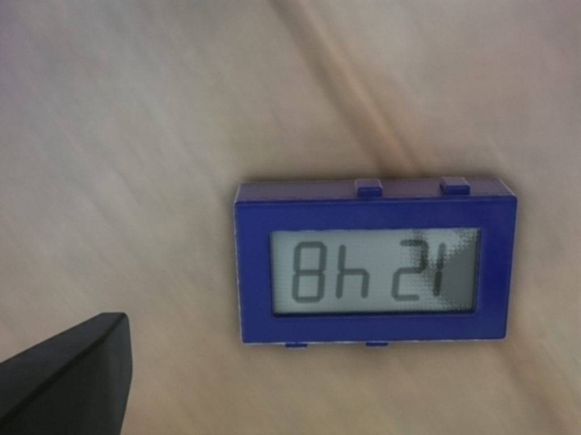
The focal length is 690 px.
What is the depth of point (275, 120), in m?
0.151
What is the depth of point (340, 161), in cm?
15.4
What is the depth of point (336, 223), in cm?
14.3
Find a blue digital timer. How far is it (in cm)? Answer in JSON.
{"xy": [404, 242], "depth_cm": 14.6}
